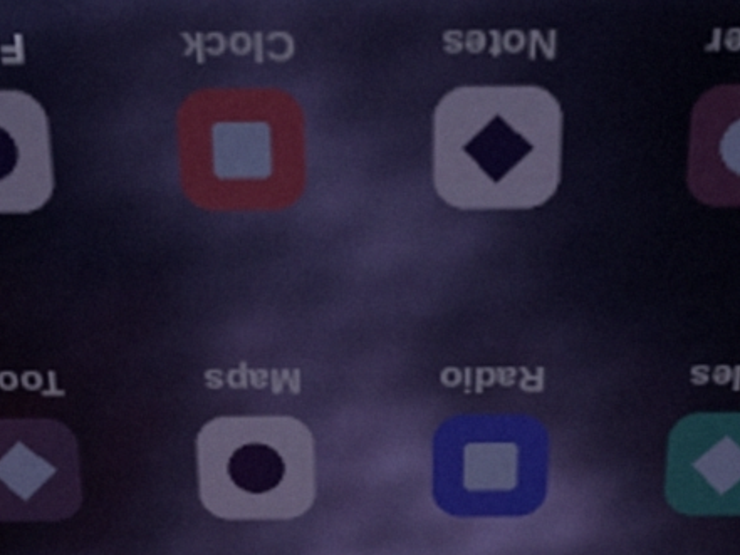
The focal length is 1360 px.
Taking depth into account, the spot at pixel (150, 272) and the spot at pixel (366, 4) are 24 millimeters apart.
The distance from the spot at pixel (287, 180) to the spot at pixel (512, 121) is 16 millimeters.
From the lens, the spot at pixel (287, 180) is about 91 millimeters away.
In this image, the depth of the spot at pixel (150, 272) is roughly 94 millimeters.
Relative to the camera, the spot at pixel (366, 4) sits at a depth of 87 millimeters.
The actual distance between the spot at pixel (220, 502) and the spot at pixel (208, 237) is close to 21 millimeters.
